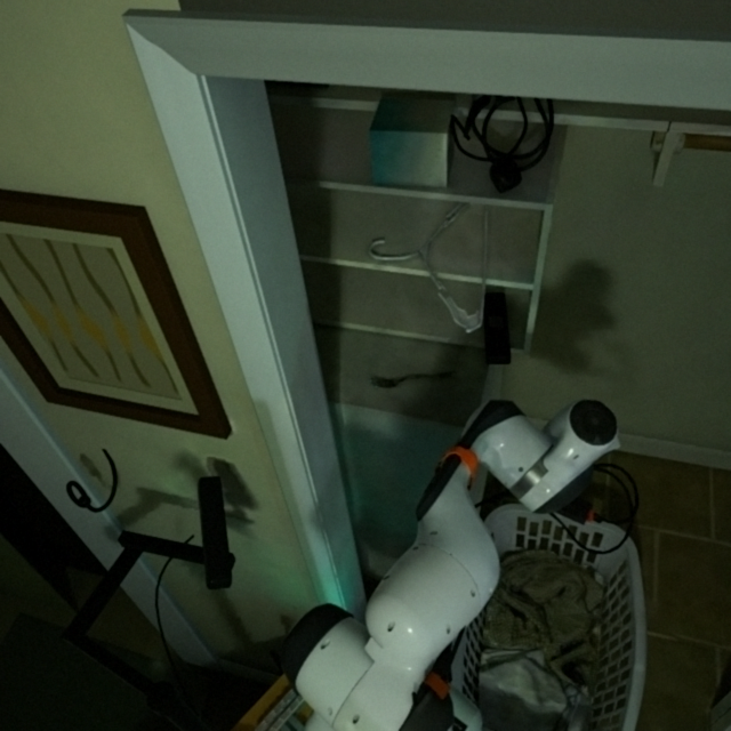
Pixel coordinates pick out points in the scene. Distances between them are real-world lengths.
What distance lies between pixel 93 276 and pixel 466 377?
31.27 inches

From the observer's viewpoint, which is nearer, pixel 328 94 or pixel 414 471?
pixel 328 94

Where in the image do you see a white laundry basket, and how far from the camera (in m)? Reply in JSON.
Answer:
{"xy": [497, 523], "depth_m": 1.835}

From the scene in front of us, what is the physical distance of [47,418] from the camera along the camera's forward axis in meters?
1.215

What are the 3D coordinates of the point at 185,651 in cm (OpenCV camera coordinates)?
(-56.3, 89.5, 215.2)

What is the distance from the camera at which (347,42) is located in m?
0.524

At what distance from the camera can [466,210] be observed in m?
1.458

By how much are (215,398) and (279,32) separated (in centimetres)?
55.8

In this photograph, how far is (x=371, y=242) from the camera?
141.2cm

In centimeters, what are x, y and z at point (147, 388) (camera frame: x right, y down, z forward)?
(-32.3, 3.5, 102.2)

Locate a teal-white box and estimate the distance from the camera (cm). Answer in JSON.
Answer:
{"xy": [417, 147], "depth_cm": 115.7}

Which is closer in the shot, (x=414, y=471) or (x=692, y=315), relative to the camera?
(x=414, y=471)

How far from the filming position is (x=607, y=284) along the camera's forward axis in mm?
1760

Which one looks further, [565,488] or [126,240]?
[565,488]

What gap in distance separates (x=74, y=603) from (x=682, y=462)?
6.927 feet

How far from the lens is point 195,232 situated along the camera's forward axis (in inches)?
28.70

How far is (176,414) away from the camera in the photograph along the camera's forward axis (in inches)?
40.84

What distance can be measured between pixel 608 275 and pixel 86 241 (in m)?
1.327

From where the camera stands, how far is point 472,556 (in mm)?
805

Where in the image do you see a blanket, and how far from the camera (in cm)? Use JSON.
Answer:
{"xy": [570, 644], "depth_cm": 175.8}
